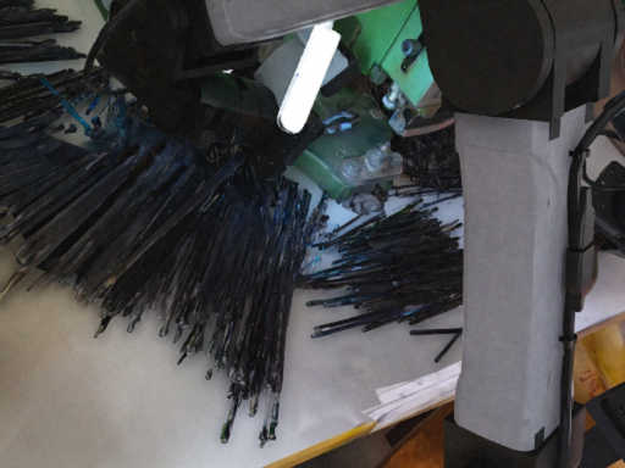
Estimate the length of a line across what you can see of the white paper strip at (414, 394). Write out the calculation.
Real span ~ 2.6 cm
Opposite edges: (408, 381), (421, 409)
Span in the image = sqrt((421 - 408)**2 + (409 - 381)**2) = 31 px
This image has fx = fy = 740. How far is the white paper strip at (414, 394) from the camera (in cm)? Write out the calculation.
Distance = focal length * real span / span in the image = 740 * 2.6 / 31 = 62.1 cm
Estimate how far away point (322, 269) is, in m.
0.660
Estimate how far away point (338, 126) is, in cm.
76.0
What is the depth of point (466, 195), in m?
0.404
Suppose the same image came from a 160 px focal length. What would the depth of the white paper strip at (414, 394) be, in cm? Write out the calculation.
Distance = focal length * real span / span in the image = 160 * 2.6 / 31 = 13.4 cm
